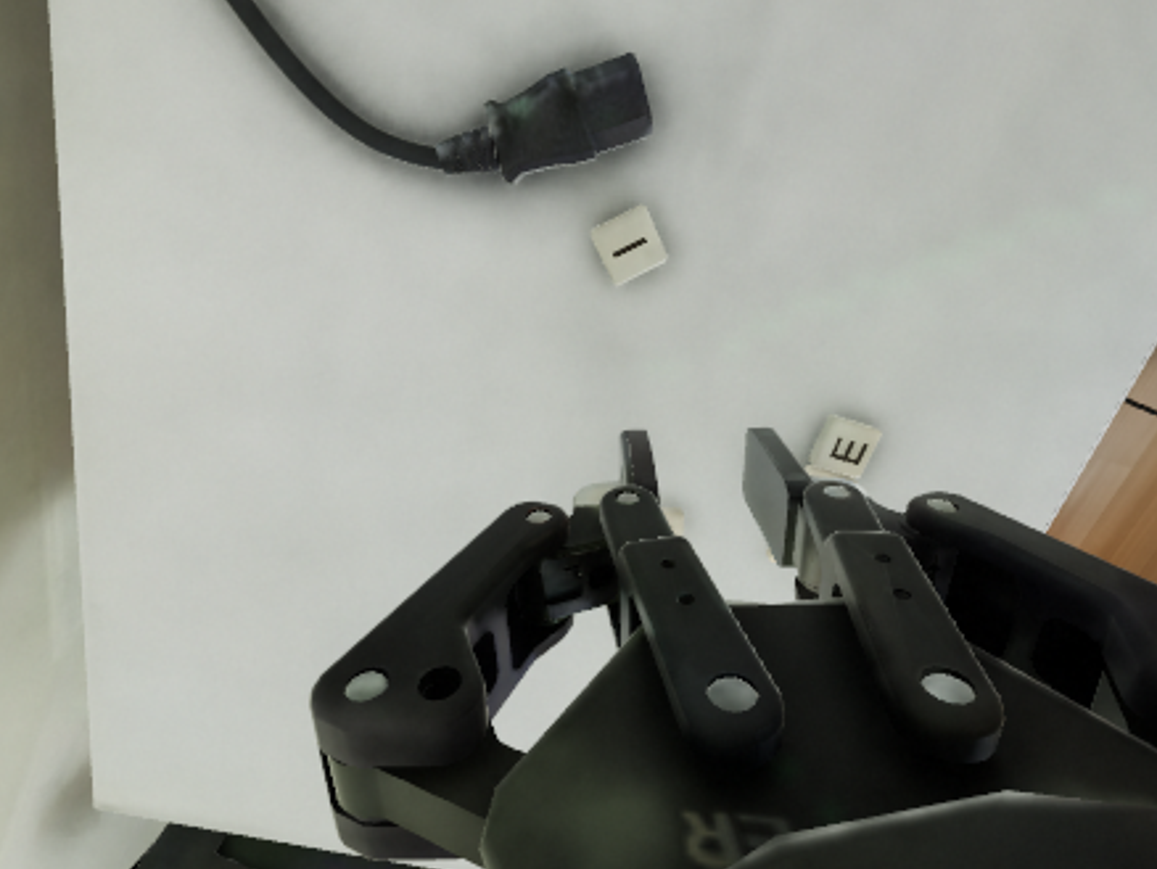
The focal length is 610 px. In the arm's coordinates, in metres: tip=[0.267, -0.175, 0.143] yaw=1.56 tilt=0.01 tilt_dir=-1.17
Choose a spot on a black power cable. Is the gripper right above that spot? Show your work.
Black power cable: at (603, 96)
Where the gripper would land: (673, 415)
Offset right in the image ≈ -0.023 m
Offset up in the image ≈ 0.097 m
Image right, in the arm's axes = (cos(yaw), sin(yaw)) = (cos(1.56), sin(1.56)) = (0.011, 1.000)
Image up, in the arm's axes = (-sin(yaw), cos(yaw)) = (-1.000, 0.011)
Move = offset right × image right + offset up × image up = -0.023 × (0.011, 1.000) + 0.097 × (-1.000, 0.011) = (-0.097, -0.022) m
Target = tip + move = (0.267, -0.175) + (-0.097, -0.022) = (0.170, -0.197) m
Distance to move = √((-0.097)² + (-0.022)²) = 0.099 m
Lined up (within 0.02 m)? 0.099 ≥ 0.02, so no
